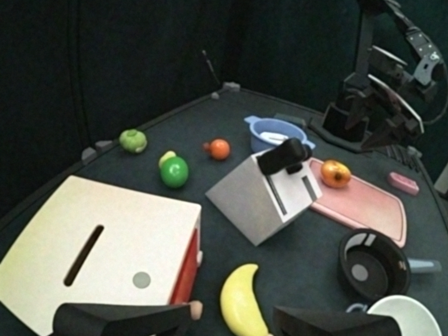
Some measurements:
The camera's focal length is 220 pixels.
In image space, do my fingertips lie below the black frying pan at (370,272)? Yes.
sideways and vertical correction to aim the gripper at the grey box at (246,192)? 8 millimeters right and 64 millimeters up.
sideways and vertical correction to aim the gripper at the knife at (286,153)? 41 millimeters right and 96 millimeters up.
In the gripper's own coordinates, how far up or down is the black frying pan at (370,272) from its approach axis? 47 millimeters down.
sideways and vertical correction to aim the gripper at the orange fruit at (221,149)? 35 millimeters left and 138 millimeters up.
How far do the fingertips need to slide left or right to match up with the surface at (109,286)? 82 millimeters left.
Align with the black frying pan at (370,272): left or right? Right.
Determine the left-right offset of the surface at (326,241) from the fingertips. 120 millimeters right.
